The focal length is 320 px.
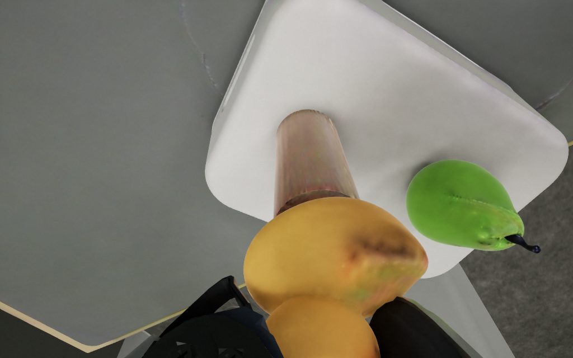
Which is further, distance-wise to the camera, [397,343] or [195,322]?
[397,343]

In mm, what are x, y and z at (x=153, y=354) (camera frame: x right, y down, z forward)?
(-15, 20, 36)

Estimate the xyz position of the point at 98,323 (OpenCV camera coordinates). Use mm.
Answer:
(-308, 236, 519)

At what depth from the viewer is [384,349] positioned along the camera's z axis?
10.3 cm

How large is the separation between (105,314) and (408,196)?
511 mm

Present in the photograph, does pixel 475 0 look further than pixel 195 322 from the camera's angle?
Yes

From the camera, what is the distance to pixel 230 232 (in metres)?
0.410

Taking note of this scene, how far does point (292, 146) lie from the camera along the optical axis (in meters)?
0.182

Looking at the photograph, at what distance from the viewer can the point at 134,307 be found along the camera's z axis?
19.57 inches

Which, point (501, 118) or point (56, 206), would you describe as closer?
point (501, 118)

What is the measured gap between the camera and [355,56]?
203 mm

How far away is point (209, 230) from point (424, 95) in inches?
11.76

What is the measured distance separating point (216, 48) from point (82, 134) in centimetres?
17.2

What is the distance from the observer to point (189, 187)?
0.370m

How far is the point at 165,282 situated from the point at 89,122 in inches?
9.97

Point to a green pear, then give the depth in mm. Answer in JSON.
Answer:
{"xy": [453, 216], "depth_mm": 196}

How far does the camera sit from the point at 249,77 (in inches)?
8.32

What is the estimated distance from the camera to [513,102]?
226mm
